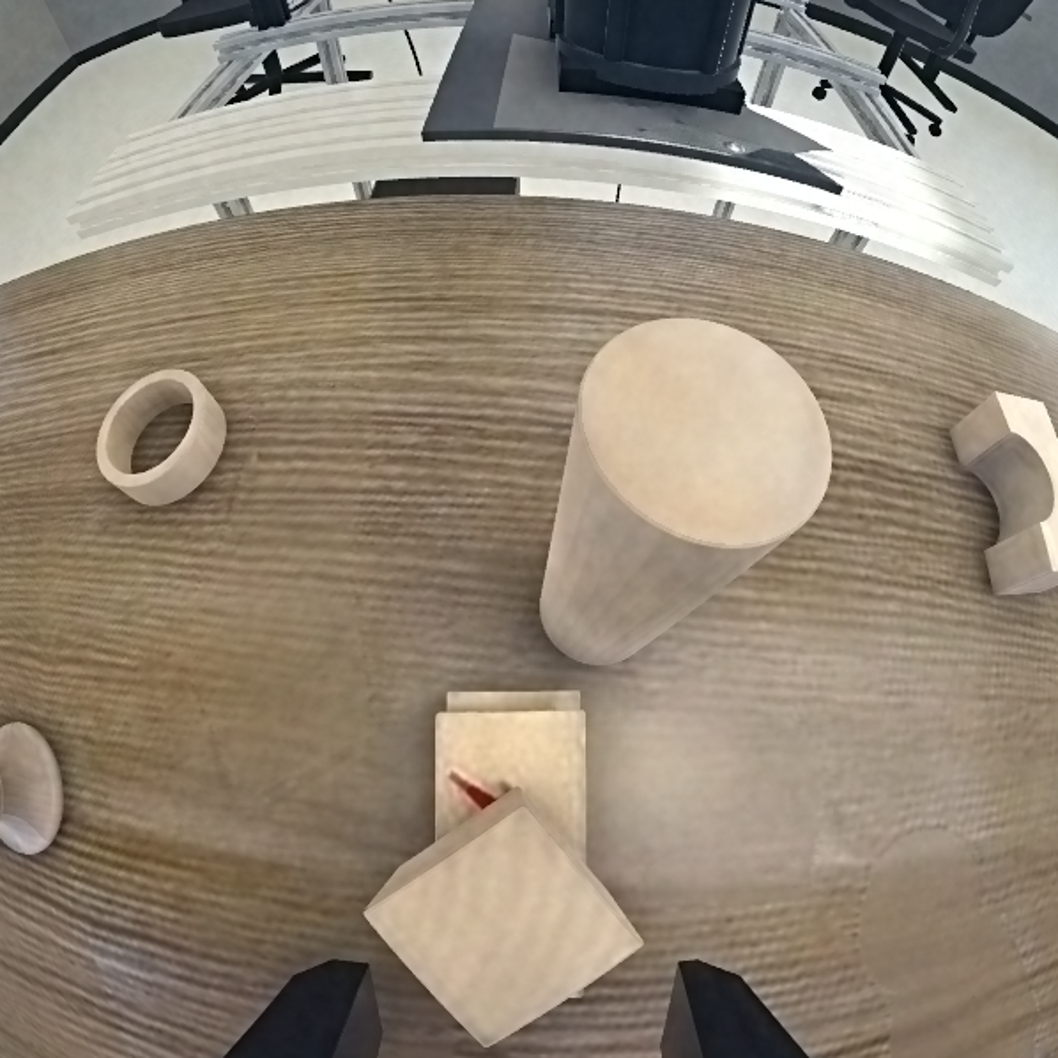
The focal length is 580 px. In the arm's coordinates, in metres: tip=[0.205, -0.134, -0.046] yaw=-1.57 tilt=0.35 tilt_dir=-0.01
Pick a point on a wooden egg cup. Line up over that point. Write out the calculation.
Wooden egg cup: pixel (25, 775)
Where the gripper would land: (519, 980)
Offset right in the image ≈ -0.150 m
Offset up in the image ≈ 0.028 m
Image right, in the arm's axes = (cos(yaw), sin(yaw)) = (cos(-1.57), sin(-1.57)) = (0.001, -1.000)
Image up, in the arm's axes = (-sin(yaw), cos(yaw)) = (1.000, 0.001)
Move = offset right × image right + offset up × image up = -0.150 × (0.001, -1.000) + 0.028 × (1.000, 0.001) = (0.028, 0.150) m
New position = tip + move = (0.205, -0.134) + (0.028, 0.150) = (0.233, 0.016) m
Distance to move = √(0.028² + 0.150²) = 0.153 m
Lined up already (within 0.02 m)? 0.153 ≥ 0.02, so no
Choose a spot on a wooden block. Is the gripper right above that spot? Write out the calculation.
Wooden block: pixel (1048, 540)
Where the gripper would land: (519, 980)
Offset right in the image ≈ 0.159 m
Offset up in the image ≈ 0.098 m
Image right, in the arm's axes = (cos(yaw), sin(yaw)) = (cos(-1.57), sin(-1.57)) = (0.001, -1.000)
Image up, in the arm's axes = (-sin(yaw), cos(yaw)) = (1.000, 0.001)
Move = offset right × image right + offset up × image up = 0.159 × (0.001, -1.000) + 0.098 × (1.000, 0.001) = (0.098, -0.159) m
New position = tip + move = (0.205, -0.134) + (0.098, -0.159) = (0.303, -0.293) m
Distance to move = √(0.098² + (-0.159)²) = 0.187 m
Lined up (within 0.02 m)? 0.187 ≥ 0.02, so no
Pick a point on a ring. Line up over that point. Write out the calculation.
Ring: pixel (177, 466)
Where the gripper would land: (519, 980)
Offset right in the image ≈ -0.097 m
Offset up in the image ≈ 0.121 m
Image right, in the arm's axes = (cos(yaw), sin(yaw)) = (cos(-1.57), sin(-1.57)) = (0.001, -1.000)
Image up, in the arm's axes = (-sin(yaw), cos(yaw)) = (1.000, 0.001)
Move = offset right × image right + offset up × image up = -0.097 × (0.001, -1.000) + 0.121 × (1.000, 0.001) = (0.121, 0.097) m
New position = tip + move = (0.205, -0.134) + (0.121, 0.097) = (0.326, -0.037) m
Distance to move = √(0.121² + 0.097²) = 0.155 m
Lined up already (within 0.02 m)? 0.155 ≥ 0.02, so no
